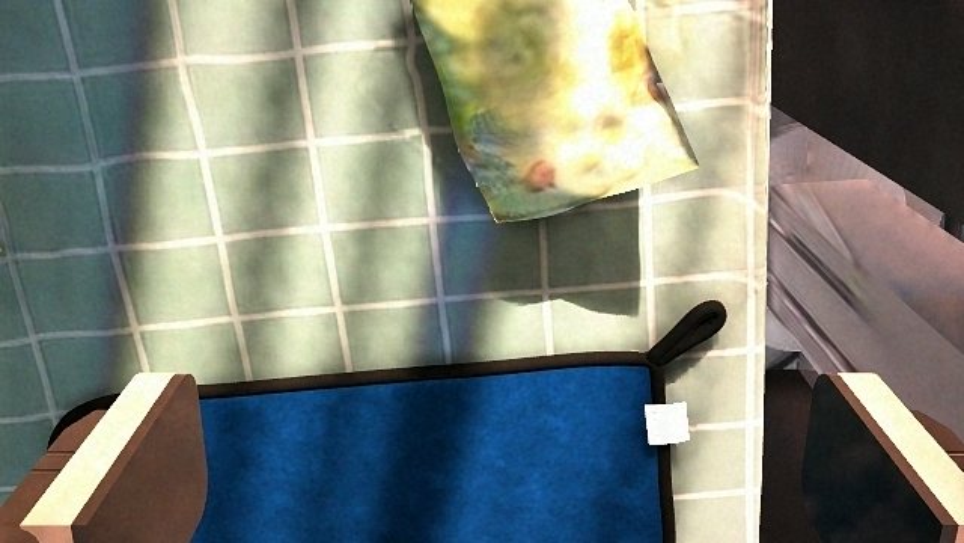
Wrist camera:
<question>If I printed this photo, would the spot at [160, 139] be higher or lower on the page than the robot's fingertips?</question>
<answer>Higher.</answer>
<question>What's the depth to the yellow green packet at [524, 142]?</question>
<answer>37.7 centimeters.</answer>
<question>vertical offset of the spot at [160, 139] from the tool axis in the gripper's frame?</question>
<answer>Down: 1.9 centimeters.</answer>
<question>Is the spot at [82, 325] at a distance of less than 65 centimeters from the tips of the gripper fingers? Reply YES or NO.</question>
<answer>YES.</answer>
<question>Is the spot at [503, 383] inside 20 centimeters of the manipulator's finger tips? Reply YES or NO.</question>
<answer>NO.</answer>
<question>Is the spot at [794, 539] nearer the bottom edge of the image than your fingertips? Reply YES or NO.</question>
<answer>YES.</answer>
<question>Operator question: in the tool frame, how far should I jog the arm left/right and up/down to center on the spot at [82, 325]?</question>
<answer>Left: 18.6 centimeters, then down: 10.4 centimeters.</answer>
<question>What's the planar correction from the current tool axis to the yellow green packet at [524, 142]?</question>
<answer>Right: 1.4 centimeters, then down: 1.5 centimeters.</answer>
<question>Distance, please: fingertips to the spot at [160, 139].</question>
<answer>30.6 centimeters.</answer>
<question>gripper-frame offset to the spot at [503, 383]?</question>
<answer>Right: 0.7 centimeters, then down: 13.3 centimeters, then forward: 26.9 centimeters.</answer>
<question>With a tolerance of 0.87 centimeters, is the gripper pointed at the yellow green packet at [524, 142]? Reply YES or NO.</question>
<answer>NO.</answer>
